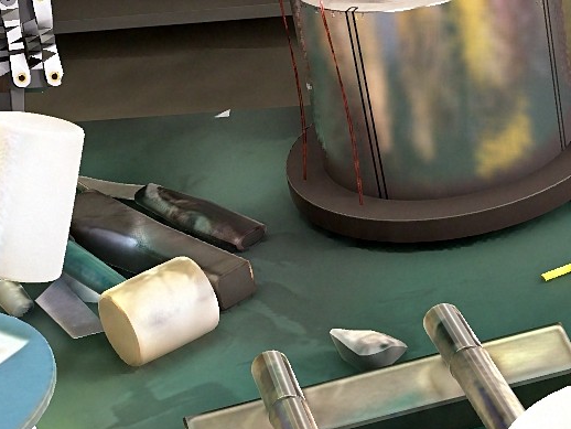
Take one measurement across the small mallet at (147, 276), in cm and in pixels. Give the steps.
Real size ≈ 5.5 cm
Edge pixels: (98, 310), (176, 256)
Size in pixels = √((176 - 98)² + (310 - 256)²) = 95 px
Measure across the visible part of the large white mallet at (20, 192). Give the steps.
Real size ≈ 9.2 cm
Edge pixels: (7, 280), (33, 113)
Size in pixels = √((33 - 7)² + (280 - 113)²) = 169 px
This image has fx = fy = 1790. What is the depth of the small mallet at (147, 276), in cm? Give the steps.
Distance from the camera = focal length × real size / size in pixels = 1790 × 5.5 / 95 = 103.6 cm
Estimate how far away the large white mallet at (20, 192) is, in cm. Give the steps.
Distance from the camera = focal length × real size / size in pixels = 1790 × 9.2 / 169 = 97.4 cm
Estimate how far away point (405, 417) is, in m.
0.89
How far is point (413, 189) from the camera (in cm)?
107.0
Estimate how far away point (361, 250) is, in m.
1.08
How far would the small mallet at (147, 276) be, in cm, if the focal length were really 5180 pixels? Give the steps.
Distance from the camera = focal length × real size / size in pixels = 5180 × 5.5 / 95 = 299.9 cm
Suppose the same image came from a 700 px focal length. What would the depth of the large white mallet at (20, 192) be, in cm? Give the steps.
Distance from the camera = focal length × real size / size in pixels = 700 × 9.2 / 169 = 38.1 cm
